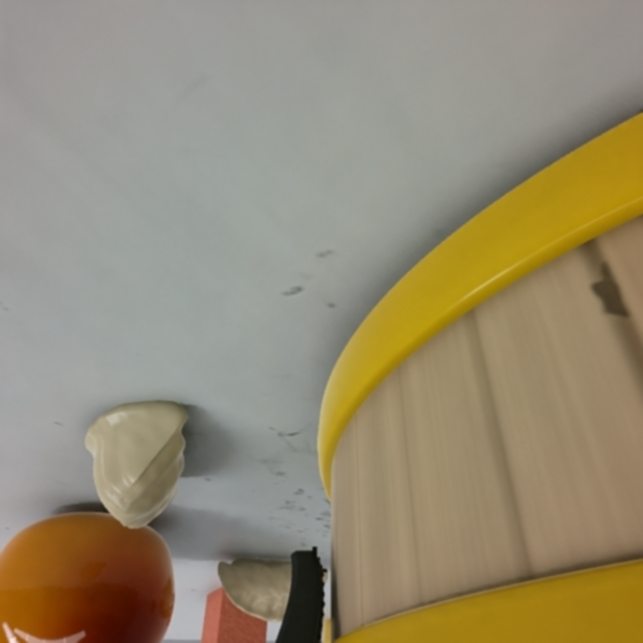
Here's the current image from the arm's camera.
Prompt: Estimate the camera's range to pixel <514, 21>.
Response: 6.9 cm

Prompt: For the log: distance between pixel <289, 166> and the beige dumpling at <153, 435>?
Response: 9.5 cm

Prompt: How far apart, point to point, are pixel <638, 155> and pixel <612, 424>?
Response: 3.3 cm

Prompt: In three-dimensional space, how far apart are pixel <514, 21> and pixel <122, 400>?
Response: 13.4 cm

Prompt: Do you think pixel <638, 155> or pixel <363, 398> is closer to the camera?
Response: Pixel <638, 155>

